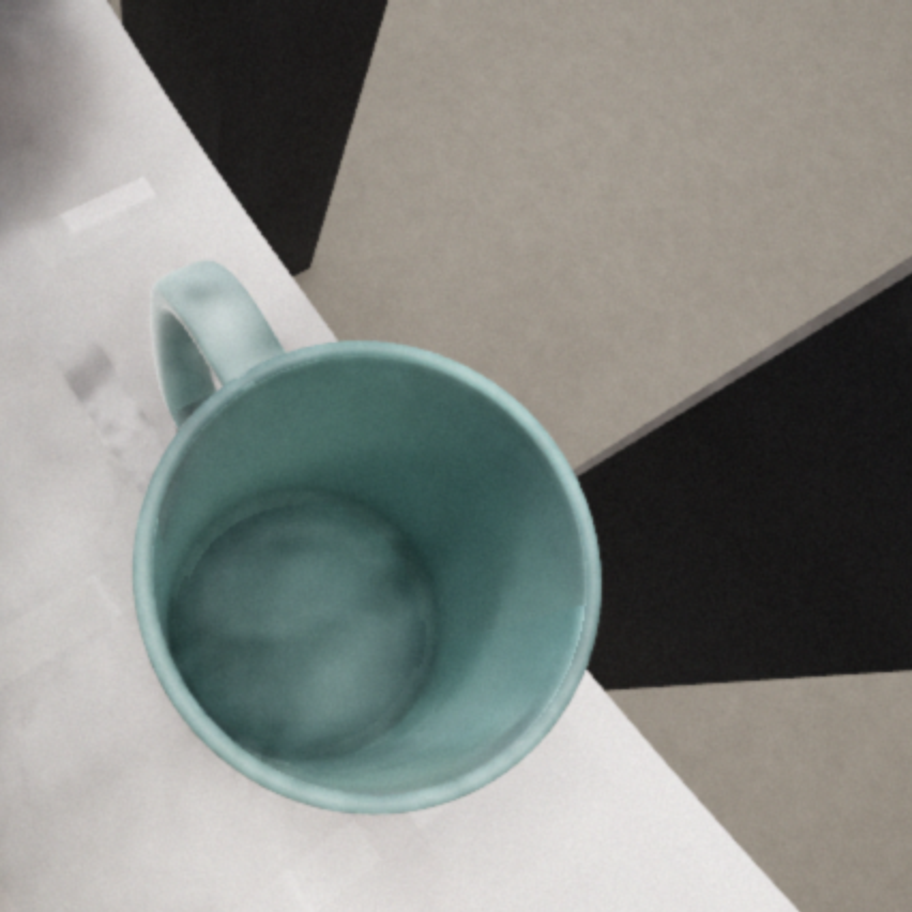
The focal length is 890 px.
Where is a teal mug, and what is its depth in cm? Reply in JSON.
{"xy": [399, 572], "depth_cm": 24.0}
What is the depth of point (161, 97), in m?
0.261
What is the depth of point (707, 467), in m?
0.405
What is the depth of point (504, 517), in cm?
17.8
